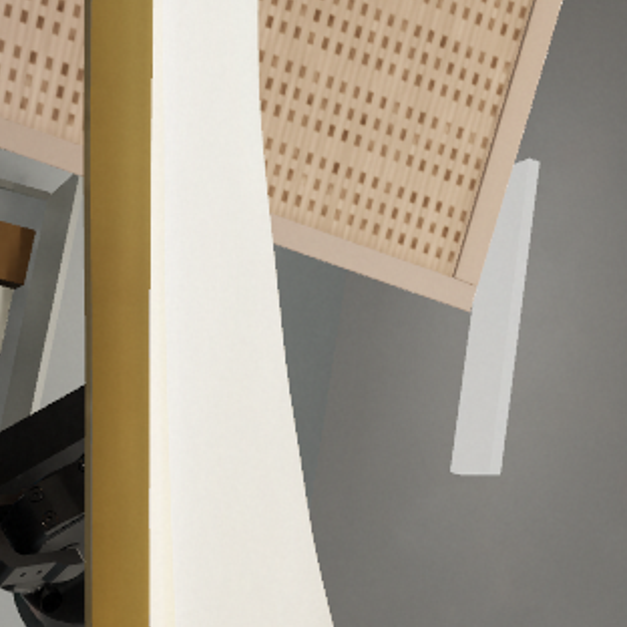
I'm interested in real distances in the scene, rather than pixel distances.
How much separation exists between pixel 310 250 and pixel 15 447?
713 mm

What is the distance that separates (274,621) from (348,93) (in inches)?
41.77

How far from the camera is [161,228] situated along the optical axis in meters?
0.119

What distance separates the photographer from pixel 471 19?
4.133 ft

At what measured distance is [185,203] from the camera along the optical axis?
15.1 centimetres

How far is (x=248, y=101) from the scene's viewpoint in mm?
211

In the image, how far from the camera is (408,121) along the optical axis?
1.244m

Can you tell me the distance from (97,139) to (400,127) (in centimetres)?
118.7

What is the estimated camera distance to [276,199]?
1.186 meters

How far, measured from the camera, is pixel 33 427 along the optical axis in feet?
1.714

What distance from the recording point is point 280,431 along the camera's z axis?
0.692ft

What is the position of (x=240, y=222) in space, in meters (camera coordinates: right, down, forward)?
(-0.013, -0.016, 0.200)

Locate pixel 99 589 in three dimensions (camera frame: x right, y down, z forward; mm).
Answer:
(-15, 19, 75)

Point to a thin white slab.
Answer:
(203, 366)
